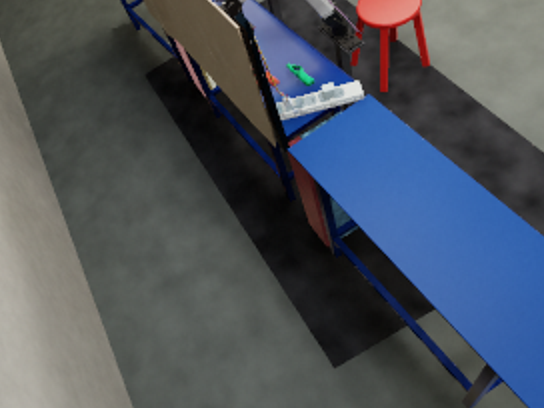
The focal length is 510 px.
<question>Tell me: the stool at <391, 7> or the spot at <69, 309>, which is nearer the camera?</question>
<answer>spot at <69, 309></answer>
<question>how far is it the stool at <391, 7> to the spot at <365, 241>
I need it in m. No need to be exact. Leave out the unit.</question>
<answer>1.2</answer>
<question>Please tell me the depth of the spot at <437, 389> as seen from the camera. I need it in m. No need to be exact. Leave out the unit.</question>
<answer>2.2</answer>
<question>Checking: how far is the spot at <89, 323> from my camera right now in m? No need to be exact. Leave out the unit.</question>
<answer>2.4</answer>
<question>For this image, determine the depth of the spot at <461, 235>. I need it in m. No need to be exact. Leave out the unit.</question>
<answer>1.7</answer>
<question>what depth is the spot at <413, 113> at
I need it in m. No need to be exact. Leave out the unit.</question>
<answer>2.9</answer>
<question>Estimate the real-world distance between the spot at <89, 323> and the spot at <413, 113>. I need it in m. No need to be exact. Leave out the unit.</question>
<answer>2.0</answer>
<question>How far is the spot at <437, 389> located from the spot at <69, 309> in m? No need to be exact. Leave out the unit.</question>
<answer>1.6</answer>
